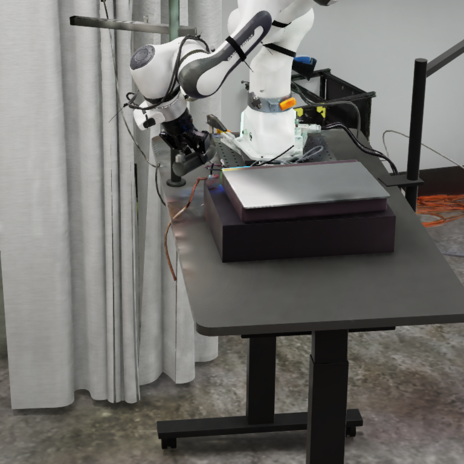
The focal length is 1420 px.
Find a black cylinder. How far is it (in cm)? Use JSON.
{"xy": [190, 161], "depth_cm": 347.2}
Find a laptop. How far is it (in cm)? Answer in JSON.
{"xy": [320, 188], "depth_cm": 325.8}
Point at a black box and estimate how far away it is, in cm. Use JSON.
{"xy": [277, 243], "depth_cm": 321.4}
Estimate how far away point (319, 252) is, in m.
3.240
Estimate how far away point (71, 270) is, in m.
4.372
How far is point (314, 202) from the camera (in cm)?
318.1
